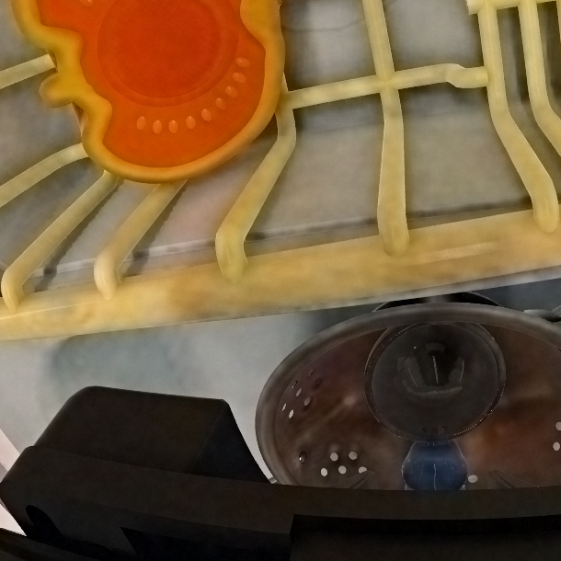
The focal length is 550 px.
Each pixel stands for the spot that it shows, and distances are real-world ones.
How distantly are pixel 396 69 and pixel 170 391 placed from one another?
0.127m

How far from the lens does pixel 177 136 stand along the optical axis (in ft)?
0.349

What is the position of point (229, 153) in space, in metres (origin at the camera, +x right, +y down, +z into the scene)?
(-0.011, -0.027, 0.114)

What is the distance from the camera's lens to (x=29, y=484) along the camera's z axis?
0.046 metres

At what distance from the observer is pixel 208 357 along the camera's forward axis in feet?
0.628

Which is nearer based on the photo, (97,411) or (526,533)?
(526,533)

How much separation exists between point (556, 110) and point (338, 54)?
0.171ft

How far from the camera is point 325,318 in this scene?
0.170 m

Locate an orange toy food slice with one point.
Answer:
(118, 40)

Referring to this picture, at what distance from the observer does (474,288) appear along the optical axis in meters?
0.087

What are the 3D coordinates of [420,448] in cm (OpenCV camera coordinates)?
(3.6, 4.6, 14.0)

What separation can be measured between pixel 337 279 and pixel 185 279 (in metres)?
0.026

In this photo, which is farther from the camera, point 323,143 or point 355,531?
point 323,143

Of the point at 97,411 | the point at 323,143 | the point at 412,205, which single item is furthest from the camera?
the point at 323,143

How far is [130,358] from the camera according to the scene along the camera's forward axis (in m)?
0.168

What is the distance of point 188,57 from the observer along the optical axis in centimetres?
9.4

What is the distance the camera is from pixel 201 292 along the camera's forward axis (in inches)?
3.42

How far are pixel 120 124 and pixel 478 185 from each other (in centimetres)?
6.8
